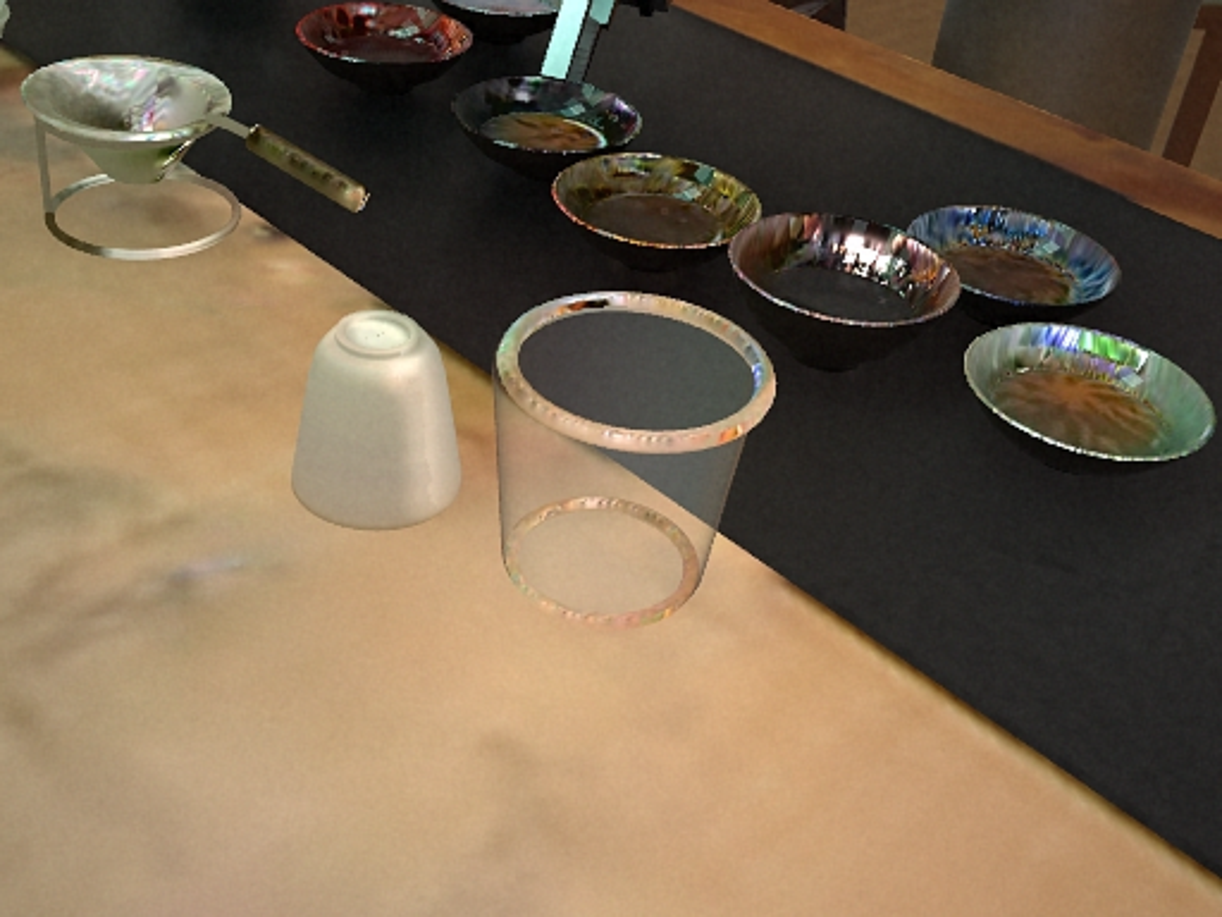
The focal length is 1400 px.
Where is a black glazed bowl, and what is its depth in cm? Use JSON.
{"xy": [559, 127], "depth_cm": 64.6}
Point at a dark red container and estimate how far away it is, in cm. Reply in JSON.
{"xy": [390, 51], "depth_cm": 70.3}
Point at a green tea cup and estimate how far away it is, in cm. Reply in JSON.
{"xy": [1065, 385], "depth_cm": 50.4}
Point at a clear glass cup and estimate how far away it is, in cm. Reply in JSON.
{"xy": [593, 466], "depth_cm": 35.3}
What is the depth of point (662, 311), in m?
0.402
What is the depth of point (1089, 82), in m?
0.882
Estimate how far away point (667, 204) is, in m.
0.592
